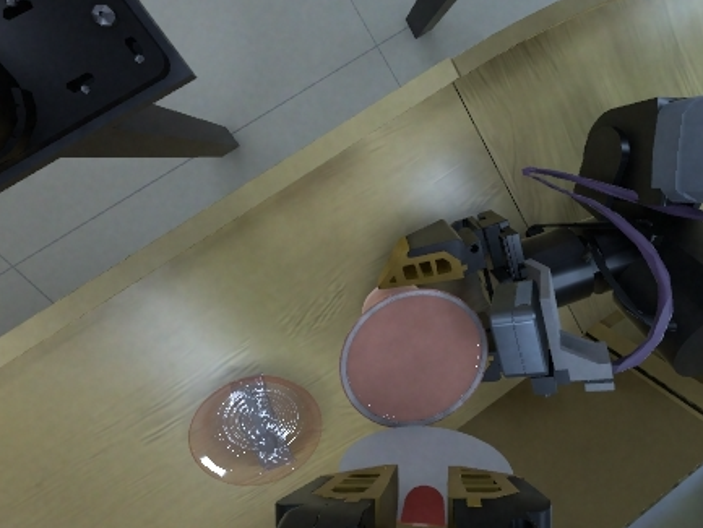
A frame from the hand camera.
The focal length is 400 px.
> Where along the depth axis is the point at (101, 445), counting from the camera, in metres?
0.327 metres from the camera.
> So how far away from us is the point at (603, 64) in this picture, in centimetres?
Roughly 27.0 centimetres from the viewpoint.
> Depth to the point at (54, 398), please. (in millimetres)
Looks like 316 millimetres.
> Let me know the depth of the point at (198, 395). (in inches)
Its depth is about 12.7 inches.
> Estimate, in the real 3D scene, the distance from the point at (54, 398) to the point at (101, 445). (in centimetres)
Best guess: 4.5 centimetres.
